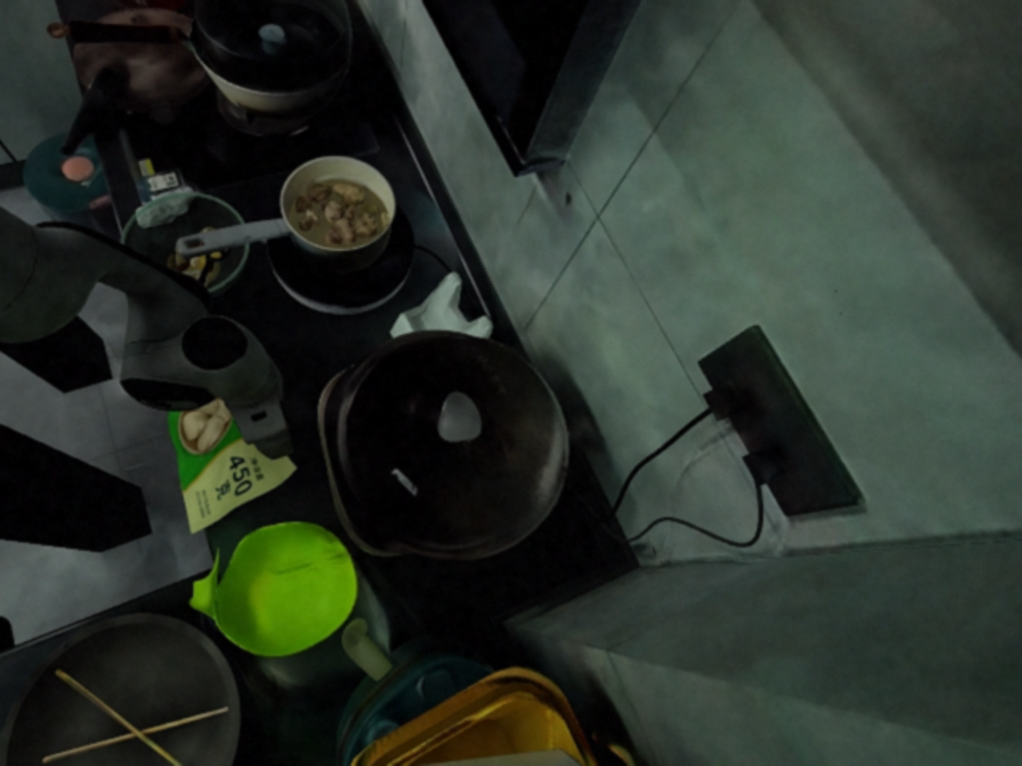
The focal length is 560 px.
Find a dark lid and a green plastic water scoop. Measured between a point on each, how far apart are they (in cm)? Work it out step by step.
Dark lid: at (489, 449), depth ≈ 69.1 cm
Green plastic water scoop: at (310, 573), depth ≈ 87.3 cm
Gap in the image plane ≈ 33.8 cm
Depth gap = 87.3 - 69.1 = 18.2 cm
Total distance = √(gap in the image plane² + depth gap²) = √(33.8² + 18.2²) = 38.4 cm
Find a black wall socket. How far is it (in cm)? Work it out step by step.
Location: (804, 447)
Opposite edges: (723, 343), (827, 510)
Size in the image = √((827 - 723)² + (510 - 343)²) = 197 px
Actual size ≈ 17.3 cm
Depth = focal length · actual size / size in the image = 560 · 17.3 / 197 = 49.2 cm
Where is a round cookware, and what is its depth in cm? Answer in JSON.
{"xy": [297, 80], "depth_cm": 99.5}
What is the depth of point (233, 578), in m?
0.823
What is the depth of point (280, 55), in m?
1.061
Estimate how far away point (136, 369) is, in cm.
68.3
